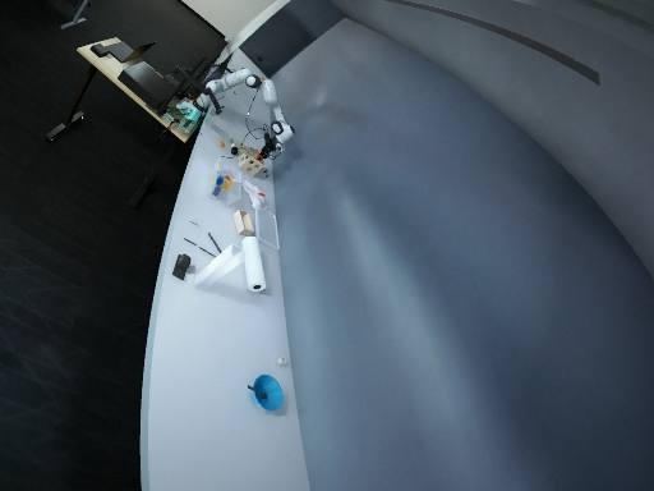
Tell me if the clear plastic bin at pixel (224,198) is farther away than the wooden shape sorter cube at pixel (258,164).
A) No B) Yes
A)
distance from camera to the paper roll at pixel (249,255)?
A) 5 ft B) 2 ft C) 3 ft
A)
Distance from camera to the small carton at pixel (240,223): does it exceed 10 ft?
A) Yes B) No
B)
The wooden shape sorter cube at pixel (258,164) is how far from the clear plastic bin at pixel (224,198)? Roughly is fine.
2 ft
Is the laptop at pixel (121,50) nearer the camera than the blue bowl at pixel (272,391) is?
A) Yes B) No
B)
